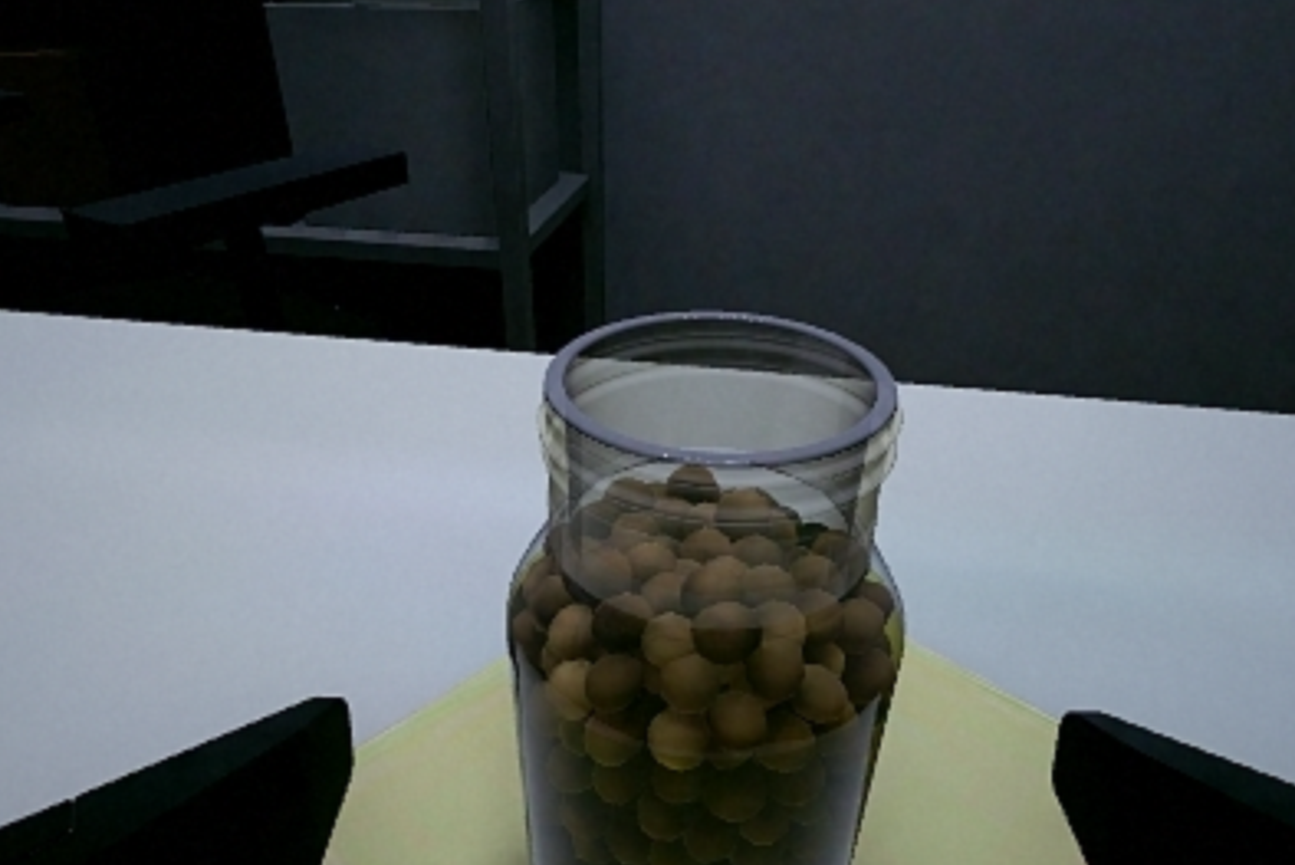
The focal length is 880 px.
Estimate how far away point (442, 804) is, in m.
0.15
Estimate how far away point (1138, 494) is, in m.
0.23
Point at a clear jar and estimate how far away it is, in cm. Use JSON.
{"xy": [708, 675], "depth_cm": 8.5}
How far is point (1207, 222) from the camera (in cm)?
125.2
